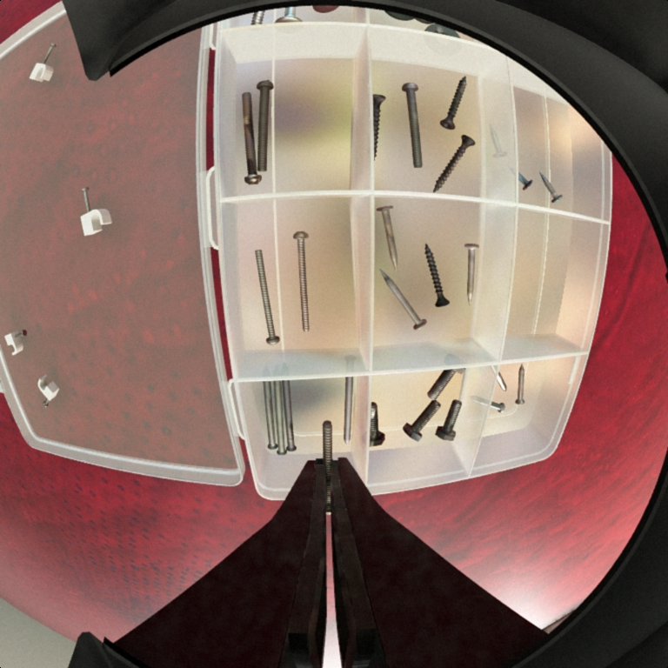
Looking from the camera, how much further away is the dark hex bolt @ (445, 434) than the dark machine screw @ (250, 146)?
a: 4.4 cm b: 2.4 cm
a: 4.4 cm
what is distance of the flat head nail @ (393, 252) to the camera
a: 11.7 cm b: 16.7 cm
a: 11.7 cm
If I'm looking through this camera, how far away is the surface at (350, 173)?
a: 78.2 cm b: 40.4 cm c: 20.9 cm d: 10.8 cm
d: 10.8 cm
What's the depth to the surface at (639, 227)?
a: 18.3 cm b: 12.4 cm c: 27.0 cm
b: 12.4 cm
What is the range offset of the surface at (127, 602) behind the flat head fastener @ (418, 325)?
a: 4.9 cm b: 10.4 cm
b: 10.4 cm
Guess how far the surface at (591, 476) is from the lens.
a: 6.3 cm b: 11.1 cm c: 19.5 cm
c: 19.5 cm
